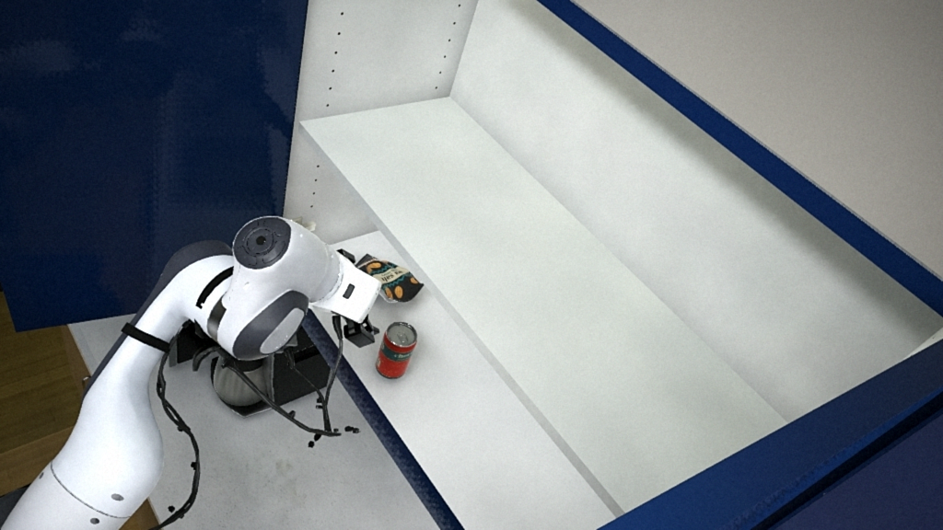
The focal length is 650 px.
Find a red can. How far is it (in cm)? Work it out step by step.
Position in the image: (406, 335)
Endpoints: (386, 378), (405, 322)
Apparent size = √((405 - 386)² + (378 - 322)²) = 59 px
True size ≈ 10.9 cm
Depth = focal length · true size / apparent size = 650 · 10.9 / 59 = 120.1 cm
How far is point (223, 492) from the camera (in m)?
1.578
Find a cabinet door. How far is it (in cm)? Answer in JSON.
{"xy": [751, 479], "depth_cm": 26.7}
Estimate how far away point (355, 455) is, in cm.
174.0
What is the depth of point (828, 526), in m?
0.508
